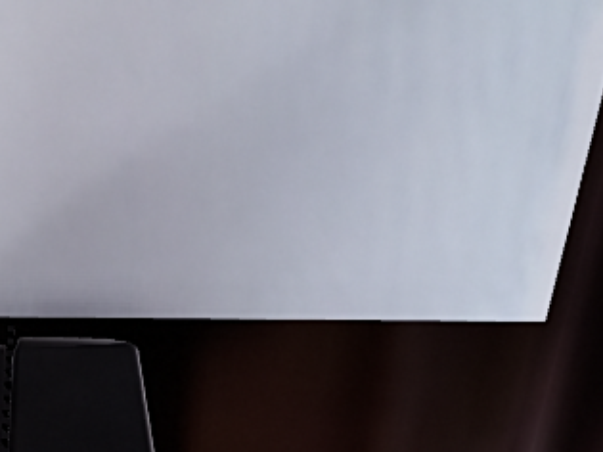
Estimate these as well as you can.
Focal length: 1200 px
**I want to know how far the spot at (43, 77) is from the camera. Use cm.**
7.2 centimeters

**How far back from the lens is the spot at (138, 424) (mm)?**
70 millimeters

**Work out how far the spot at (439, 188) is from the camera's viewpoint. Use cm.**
8.0 centimeters

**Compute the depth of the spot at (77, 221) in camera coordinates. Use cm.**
7.7 centimeters

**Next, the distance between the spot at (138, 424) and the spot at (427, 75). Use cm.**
2.7 centimeters

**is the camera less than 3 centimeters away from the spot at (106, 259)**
No

